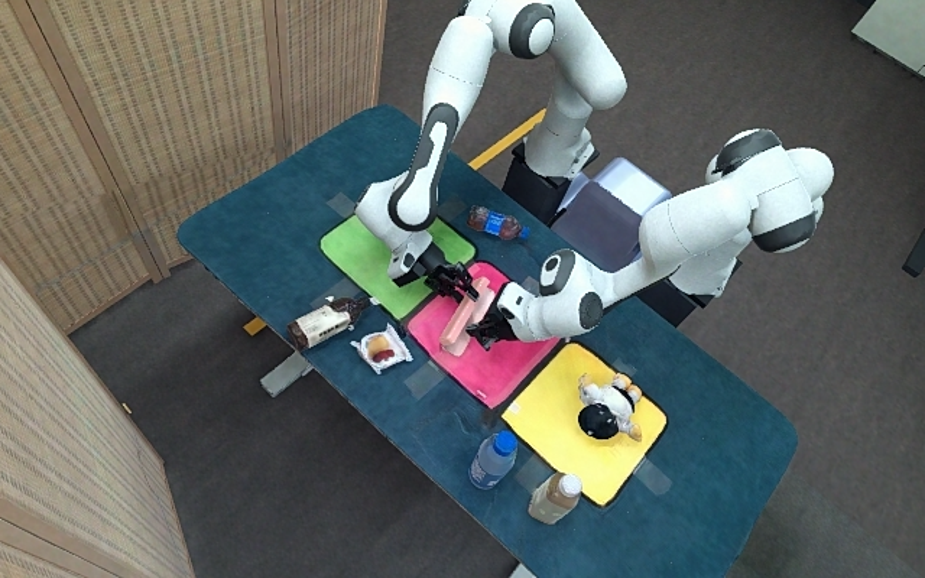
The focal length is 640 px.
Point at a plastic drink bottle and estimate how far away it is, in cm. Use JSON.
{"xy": [502, 229], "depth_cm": 161.0}
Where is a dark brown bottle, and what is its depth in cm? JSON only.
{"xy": [323, 324], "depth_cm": 136.8}
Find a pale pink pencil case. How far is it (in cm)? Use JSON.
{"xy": [457, 337], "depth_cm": 146.4}
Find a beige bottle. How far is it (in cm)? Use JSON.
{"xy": [541, 509], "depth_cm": 124.4}
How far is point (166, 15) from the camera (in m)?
1.508
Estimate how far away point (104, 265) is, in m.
1.987
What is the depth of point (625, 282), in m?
1.283
